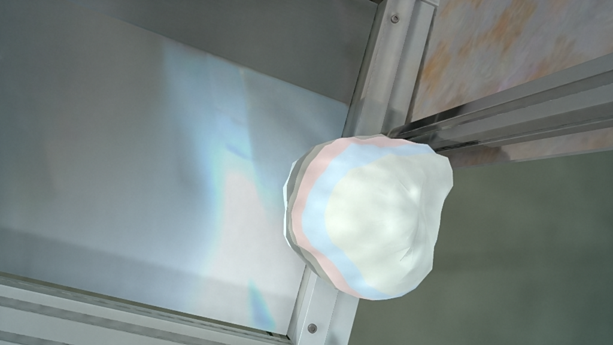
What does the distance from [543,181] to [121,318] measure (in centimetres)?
145.4

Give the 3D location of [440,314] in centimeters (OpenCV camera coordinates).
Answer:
(41.7, 44.2, 135.9)

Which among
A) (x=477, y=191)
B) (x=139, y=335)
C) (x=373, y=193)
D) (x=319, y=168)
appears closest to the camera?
(x=373, y=193)

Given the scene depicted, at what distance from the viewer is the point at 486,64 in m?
0.400

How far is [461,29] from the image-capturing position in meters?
0.468

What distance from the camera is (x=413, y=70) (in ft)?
1.745

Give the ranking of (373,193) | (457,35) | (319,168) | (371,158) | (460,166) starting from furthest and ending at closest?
1. (457,35)
2. (460,166)
3. (319,168)
4. (371,158)
5. (373,193)

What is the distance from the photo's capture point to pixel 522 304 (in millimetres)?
1439

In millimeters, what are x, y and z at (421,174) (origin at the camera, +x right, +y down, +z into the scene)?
(80, 1, 304)

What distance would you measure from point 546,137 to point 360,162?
0.128 metres

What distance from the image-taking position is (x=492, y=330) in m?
1.404

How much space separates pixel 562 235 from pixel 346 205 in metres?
1.477

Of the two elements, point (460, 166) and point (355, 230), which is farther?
point (460, 166)

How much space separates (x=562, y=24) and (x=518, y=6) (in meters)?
0.070

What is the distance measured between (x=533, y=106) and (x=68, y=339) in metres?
0.446

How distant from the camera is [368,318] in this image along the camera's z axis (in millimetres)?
1298

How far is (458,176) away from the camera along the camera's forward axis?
1405mm

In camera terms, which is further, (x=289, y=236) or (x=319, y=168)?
(x=289, y=236)

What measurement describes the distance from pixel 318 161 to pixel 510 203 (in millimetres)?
1275

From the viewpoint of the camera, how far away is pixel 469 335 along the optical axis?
4.532 ft

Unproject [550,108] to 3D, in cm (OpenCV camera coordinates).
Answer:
(14.5, -3.8, 25.9)

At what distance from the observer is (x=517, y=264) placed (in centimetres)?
144.2

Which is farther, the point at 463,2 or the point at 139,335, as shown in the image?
the point at 463,2
